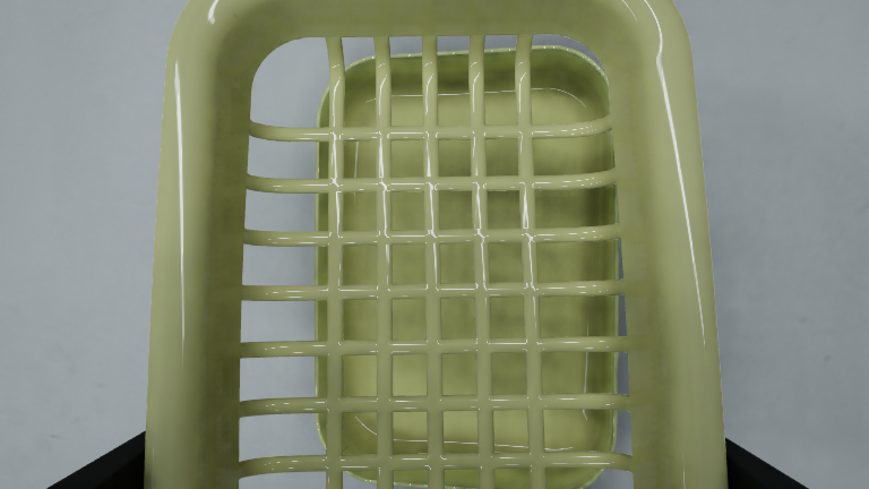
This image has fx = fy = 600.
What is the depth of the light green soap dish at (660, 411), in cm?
9.2
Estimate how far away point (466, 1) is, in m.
0.101
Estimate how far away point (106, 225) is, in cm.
20.8
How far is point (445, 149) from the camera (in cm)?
18.4
